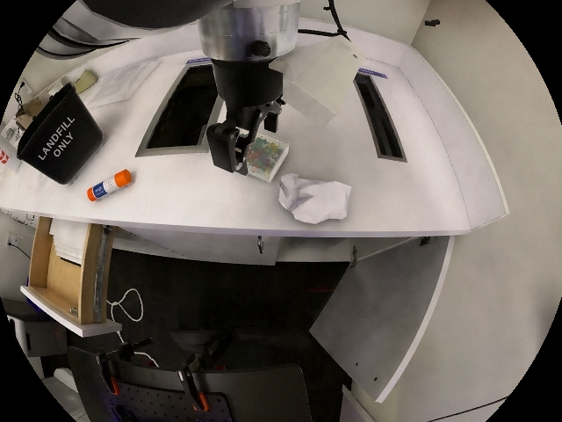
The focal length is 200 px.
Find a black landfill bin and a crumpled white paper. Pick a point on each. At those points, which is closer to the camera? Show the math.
Black landfill bin: pixel (60, 159), depth ≈ 23.4 cm
Crumpled white paper: pixel (333, 203), depth ≈ 27.0 cm
Comparison: 23.4 < 27.0
Closer: black landfill bin
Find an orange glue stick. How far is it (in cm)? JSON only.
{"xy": [97, 192], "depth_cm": 26.6}
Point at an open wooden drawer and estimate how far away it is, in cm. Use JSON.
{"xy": [76, 300], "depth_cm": 33.2}
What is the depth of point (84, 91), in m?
0.438
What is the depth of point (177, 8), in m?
0.039
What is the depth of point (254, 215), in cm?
29.0
